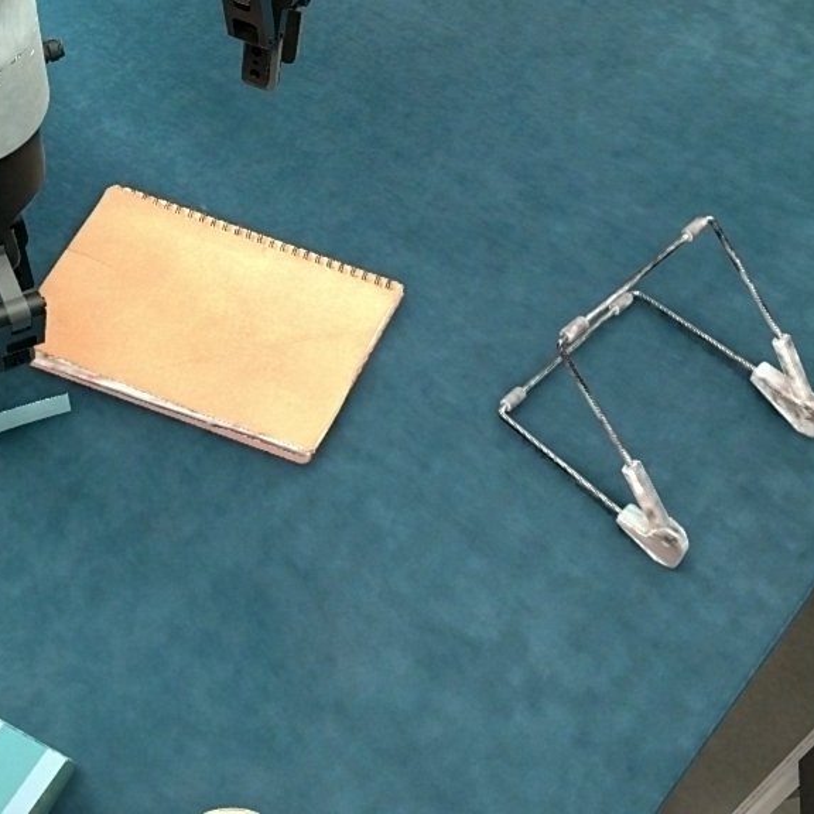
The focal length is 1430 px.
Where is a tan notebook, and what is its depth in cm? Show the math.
Location: (231, 293)
Edges: (55, 265), (357, 375)
Span in pixels = sqrt((357 - 55)^2 + (375 - 265)^2) = 321 px
Actual span: about 20.8 cm
Distance from the camera = focal length * actual span / span in pixels = 1430 * 20.8 / 321 = 92.7 cm
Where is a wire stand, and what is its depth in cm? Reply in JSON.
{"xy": [662, 550], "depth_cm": 85.8}
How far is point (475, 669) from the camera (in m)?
0.816
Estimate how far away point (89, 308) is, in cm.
90.1
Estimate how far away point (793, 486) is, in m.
0.910
